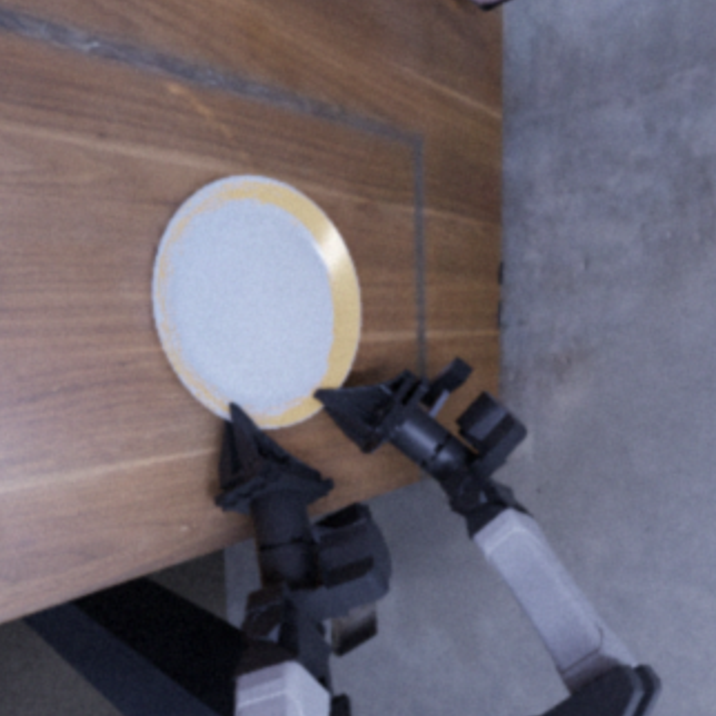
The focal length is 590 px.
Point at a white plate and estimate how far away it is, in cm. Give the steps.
Position in the image: (252, 247)
Edge pixels: (256, 176), (256, 424)
Size in the image = 424 - 176 = 248 px
Actual size ~ 25.6 cm
Depth = focal length * actual size / size in the image = 590 * 25.6 / 248 = 60.9 cm
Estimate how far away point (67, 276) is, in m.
0.494
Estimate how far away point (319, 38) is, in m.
0.662
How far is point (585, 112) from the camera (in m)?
0.869
